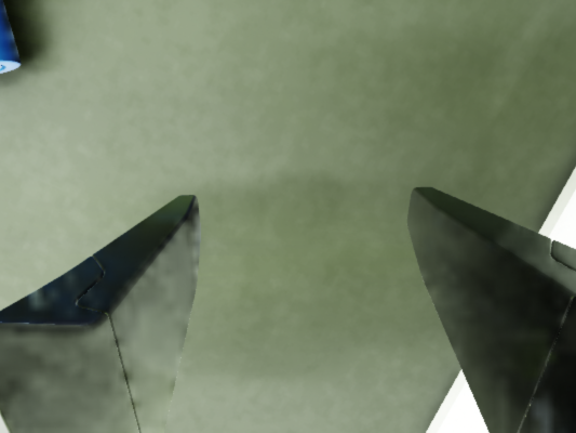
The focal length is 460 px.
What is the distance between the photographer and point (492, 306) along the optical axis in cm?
7.9

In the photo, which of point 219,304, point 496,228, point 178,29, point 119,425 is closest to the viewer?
point 119,425

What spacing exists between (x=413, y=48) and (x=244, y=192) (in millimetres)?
75

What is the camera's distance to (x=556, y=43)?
0.526 ft

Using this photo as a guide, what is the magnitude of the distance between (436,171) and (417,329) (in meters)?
0.062

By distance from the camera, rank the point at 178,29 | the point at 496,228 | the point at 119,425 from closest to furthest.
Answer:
the point at 119,425 < the point at 496,228 < the point at 178,29

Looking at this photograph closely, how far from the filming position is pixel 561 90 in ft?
0.539

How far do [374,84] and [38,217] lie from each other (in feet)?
0.420

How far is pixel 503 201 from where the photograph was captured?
173 mm

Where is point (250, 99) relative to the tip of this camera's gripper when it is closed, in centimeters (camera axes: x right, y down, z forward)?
(-1.7, -3.9, 4.8)

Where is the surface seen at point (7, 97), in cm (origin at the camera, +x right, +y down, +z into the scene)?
(-9.6, -4.0, 15.4)

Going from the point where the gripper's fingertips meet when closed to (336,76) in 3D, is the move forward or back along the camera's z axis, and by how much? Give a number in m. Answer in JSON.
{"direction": "forward", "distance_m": 0.048}

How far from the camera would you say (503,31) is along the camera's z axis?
0.520 ft

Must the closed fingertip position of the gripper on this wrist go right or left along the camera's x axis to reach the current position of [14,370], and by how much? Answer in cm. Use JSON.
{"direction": "left", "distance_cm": 2.8}

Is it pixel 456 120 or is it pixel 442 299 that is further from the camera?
pixel 456 120

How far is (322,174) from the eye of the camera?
0.546 feet

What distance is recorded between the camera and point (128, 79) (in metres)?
0.155

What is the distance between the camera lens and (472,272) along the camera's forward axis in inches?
3.28

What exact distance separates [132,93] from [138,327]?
11.0 cm

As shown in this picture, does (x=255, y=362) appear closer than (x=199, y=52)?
No

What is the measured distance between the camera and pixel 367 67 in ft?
0.520

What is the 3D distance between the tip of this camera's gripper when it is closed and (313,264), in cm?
6.7

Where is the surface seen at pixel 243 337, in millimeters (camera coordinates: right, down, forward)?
(-17, 47, 180)

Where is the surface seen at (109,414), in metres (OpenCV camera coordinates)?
(-0.023, 0.025, 0.059)

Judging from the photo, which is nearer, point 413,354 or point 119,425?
point 119,425

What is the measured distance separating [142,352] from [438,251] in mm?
60

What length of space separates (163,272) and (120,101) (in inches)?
3.90
